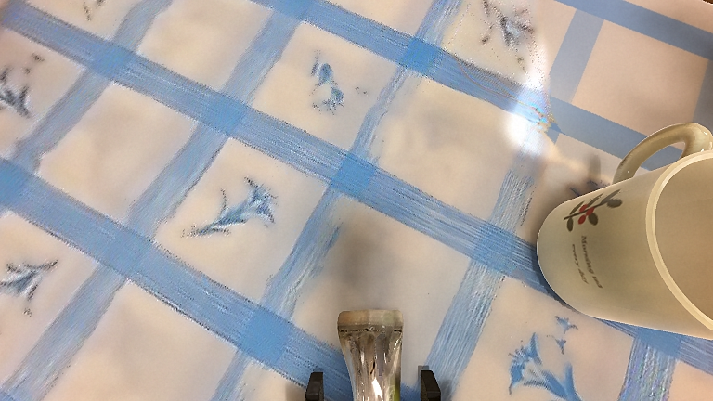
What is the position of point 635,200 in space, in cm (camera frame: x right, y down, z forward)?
(12.2, 0.0, 13.0)

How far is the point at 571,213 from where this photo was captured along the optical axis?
0.565 ft

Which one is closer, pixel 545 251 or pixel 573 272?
pixel 573 272

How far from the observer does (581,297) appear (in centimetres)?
16.7

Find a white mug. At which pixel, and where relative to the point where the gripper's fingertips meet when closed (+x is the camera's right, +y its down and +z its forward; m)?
(635,233), offset (0.108, -0.098, -0.052)

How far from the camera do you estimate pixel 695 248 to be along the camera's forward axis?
0.169 m

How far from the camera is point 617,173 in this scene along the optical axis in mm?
186

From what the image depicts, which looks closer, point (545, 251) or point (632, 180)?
point (632, 180)

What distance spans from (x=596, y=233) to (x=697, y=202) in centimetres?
6.7

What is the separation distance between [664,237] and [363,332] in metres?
0.196

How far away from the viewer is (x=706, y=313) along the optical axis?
0.490ft

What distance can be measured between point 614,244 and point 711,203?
7.2 cm

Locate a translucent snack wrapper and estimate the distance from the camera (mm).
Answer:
[369,332], 183 mm

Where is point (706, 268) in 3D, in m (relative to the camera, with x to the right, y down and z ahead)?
(0.192, 0.037, 0.163)

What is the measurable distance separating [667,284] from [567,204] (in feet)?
0.260

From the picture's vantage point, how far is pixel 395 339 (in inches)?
7.13

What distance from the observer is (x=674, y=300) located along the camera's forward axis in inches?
4.53

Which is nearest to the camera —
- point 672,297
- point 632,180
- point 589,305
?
point 672,297

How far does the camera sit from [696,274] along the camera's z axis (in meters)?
0.167
